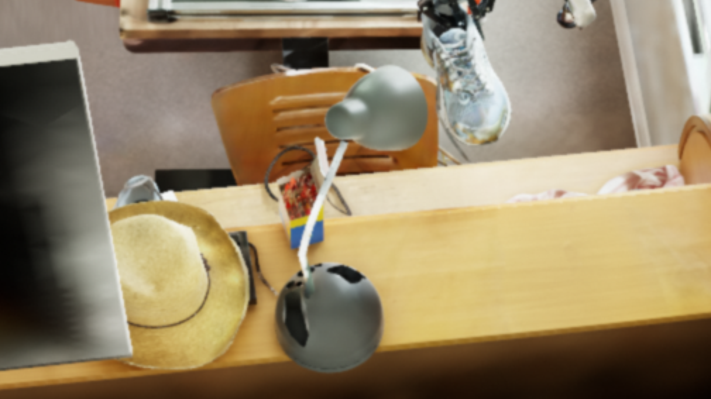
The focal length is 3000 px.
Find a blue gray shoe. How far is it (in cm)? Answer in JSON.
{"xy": [457, 72], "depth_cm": 455.4}
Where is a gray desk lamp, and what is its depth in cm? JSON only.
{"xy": [380, 113], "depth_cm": 420.7}
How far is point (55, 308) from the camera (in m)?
4.184
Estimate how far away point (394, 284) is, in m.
4.506
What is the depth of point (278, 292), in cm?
450.6
